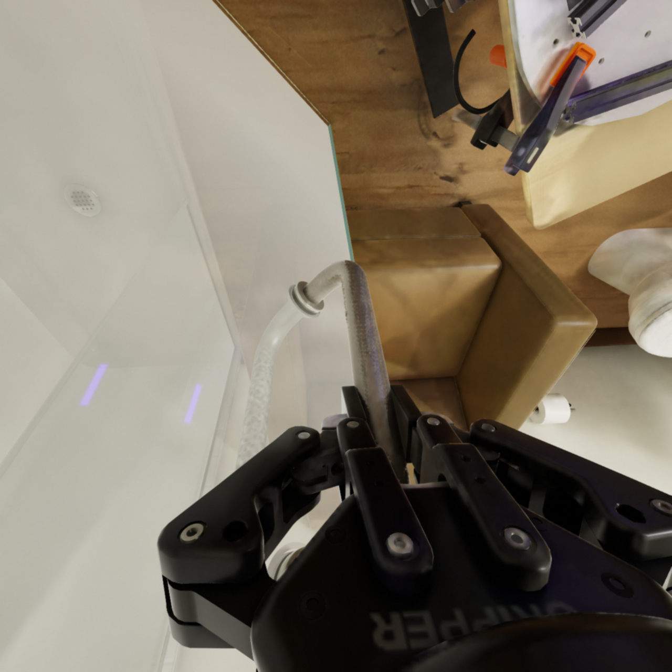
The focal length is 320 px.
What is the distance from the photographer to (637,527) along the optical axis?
0.075 m

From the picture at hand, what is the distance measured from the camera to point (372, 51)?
35.12 inches

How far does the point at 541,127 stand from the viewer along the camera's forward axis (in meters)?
0.333

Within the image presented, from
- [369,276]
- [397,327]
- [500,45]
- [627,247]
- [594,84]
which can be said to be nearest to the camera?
[594,84]

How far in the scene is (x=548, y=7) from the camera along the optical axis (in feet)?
0.951

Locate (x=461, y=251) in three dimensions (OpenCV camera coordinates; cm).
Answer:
(35.0, -23.4, 89.0)

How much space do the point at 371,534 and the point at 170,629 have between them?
0.054m

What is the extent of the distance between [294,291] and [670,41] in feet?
1.453

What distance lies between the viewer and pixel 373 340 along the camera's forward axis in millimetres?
178

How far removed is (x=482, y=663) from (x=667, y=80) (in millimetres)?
524

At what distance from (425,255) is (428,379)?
0.507 m

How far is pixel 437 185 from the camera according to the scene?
1155mm

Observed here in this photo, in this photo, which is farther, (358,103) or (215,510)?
(358,103)

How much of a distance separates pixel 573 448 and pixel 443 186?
1.129 metres

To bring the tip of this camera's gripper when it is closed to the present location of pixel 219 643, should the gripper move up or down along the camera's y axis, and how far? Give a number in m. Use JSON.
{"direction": "down", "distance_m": 0.035}

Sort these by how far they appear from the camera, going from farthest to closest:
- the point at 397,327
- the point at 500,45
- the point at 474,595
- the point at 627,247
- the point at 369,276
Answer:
1. the point at 627,247
2. the point at 397,327
3. the point at 369,276
4. the point at 500,45
5. the point at 474,595

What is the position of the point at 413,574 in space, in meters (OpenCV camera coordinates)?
(0.015, 0.045, 0.061)

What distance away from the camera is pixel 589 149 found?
39.1cm

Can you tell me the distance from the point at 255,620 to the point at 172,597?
0.025 meters

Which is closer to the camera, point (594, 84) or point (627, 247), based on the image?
point (594, 84)

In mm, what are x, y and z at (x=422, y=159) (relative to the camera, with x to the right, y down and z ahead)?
(297, -602, 1094)

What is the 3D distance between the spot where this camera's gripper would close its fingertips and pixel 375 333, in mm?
40

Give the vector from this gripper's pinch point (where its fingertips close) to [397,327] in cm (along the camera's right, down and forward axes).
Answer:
(16.6, -6.0, 79.9)

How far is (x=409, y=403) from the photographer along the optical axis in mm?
144

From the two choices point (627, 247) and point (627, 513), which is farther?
point (627, 247)

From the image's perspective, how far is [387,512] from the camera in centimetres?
7.4

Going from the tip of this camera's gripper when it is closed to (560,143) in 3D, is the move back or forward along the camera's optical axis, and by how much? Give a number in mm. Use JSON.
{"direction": "forward", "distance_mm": 215}
